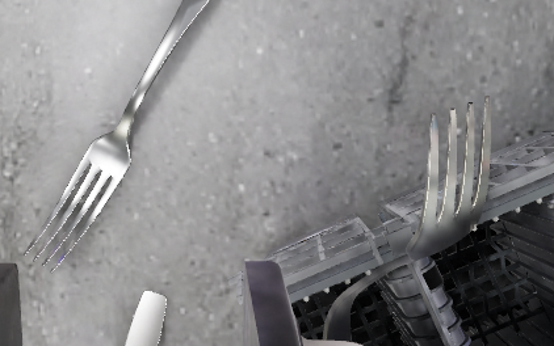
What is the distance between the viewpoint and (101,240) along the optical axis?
34.4 centimetres

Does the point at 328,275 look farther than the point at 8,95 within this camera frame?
No

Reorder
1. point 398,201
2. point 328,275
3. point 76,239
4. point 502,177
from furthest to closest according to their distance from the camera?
point 76,239 > point 398,201 > point 502,177 > point 328,275

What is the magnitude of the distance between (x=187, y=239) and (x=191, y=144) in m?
0.047

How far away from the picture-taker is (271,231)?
344mm

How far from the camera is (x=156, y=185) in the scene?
34.3cm

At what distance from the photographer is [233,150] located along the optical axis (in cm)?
34.2

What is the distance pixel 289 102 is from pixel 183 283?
0.339 ft

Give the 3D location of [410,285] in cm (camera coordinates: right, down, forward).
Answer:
(4.5, 3.8, 24.9)

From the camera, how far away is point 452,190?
7.40 inches

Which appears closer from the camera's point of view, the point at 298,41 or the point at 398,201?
the point at 398,201

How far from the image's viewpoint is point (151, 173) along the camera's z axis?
0.342 metres

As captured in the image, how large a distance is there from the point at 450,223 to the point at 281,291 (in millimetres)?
85

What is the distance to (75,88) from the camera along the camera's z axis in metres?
0.340

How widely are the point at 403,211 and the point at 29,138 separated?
0.189 metres

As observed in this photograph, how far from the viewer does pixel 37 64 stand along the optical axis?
0.340 metres

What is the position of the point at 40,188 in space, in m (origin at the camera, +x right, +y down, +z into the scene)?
(-0.120, 0.008, 0.343)
